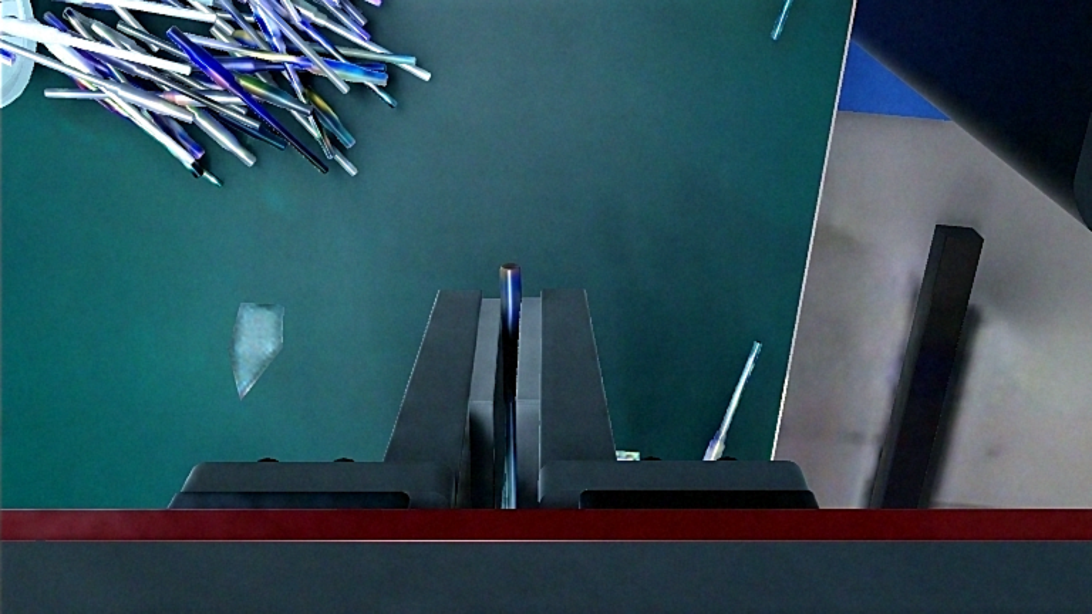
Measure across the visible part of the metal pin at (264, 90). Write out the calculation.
Actual size: about 2.1 cm
Edges: (234, 77), (312, 112)
Size in pixels = sqrt((312 - 234)^2 + (112 - 77)^2) = 85 px
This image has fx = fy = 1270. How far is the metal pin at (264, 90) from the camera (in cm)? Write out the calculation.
Distance = focal length * actual size / size in pixels = 1270 * 2.1 / 85 = 31.4 cm
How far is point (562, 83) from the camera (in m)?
0.33
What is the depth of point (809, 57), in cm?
32.5
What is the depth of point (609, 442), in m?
0.14
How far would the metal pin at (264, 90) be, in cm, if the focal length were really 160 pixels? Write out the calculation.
Distance = focal length * actual size / size in pixels = 160 * 2.1 / 85 = 4.0 cm
